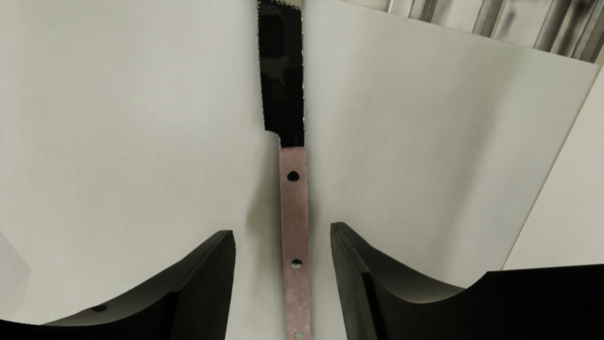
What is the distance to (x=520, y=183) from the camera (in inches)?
6.59

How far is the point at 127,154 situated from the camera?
0.516 ft

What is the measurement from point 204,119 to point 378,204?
9.0 centimetres

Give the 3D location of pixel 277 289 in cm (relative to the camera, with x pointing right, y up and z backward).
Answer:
(-1.3, -6.3, -18.5)

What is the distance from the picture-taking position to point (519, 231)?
17.6 centimetres

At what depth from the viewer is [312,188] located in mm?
165

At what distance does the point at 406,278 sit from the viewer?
0.081m

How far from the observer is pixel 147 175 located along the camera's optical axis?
161 millimetres

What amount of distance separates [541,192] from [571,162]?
1.8 centimetres

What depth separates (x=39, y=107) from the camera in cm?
14.9

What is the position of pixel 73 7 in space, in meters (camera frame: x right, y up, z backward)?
(-0.090, 0.063, -0.136)

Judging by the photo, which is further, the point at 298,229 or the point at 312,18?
the point at 298,229

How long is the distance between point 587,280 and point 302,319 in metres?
0.168

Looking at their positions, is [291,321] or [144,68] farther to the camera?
[291,321]

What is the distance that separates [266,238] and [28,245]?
0.118 m

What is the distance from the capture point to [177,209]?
0.549ft

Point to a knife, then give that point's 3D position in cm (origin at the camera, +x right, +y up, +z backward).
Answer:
(282, 107), at (-0.8, 2.6, -14.7)

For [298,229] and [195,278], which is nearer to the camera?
[195,278]
